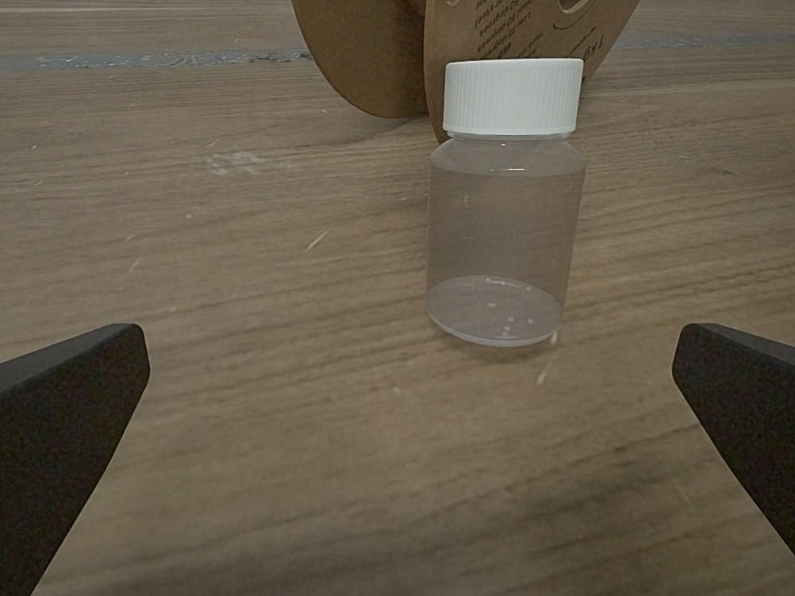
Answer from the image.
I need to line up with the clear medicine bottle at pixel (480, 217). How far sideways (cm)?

2.2 centimetres to the right

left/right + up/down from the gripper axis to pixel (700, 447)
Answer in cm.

9.1 centimetres to the right, 5.9 centimetres down

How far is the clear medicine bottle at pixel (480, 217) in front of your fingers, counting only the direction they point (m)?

0.049 metres

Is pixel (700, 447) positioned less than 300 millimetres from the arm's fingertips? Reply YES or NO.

YES

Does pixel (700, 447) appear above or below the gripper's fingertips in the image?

below

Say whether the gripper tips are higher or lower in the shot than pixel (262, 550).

higher

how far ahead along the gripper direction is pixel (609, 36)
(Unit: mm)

192 millimetres

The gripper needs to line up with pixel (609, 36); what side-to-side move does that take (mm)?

121 millimetres to the right

